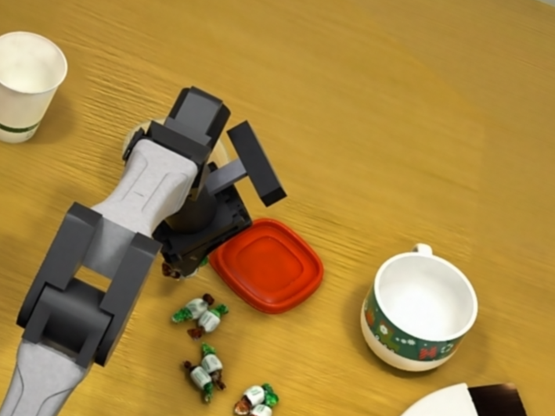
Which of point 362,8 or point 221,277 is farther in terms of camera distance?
point 362,8

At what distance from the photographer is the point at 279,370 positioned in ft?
8.74

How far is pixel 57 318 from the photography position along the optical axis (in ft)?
7.15

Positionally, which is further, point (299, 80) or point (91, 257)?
point (299, 80)

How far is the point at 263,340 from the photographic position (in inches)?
105.58

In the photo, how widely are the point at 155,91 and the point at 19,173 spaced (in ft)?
0.72

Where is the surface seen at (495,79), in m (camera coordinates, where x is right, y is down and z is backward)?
(0.275, -0.162, -3.029)

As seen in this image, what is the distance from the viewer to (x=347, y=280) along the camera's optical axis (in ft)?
9.08

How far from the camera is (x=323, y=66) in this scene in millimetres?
2961

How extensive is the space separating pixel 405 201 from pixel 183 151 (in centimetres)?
55.3

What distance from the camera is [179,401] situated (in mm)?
2602

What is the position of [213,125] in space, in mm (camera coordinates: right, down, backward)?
(-66, -85, -2467)

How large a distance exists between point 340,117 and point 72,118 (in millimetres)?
334

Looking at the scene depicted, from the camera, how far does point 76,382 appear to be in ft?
7.18

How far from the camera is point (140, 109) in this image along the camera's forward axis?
2839 mm

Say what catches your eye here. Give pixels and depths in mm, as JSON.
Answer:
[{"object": "wrapped candy", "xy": [259, 413], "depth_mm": 2601}, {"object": "red plastic lid", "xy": [275, 288], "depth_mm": 2724}, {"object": "white paper cup", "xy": [17, 63], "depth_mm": 2749}]

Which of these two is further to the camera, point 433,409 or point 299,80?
point 299,80

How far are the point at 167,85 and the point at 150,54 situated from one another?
1.97 inches
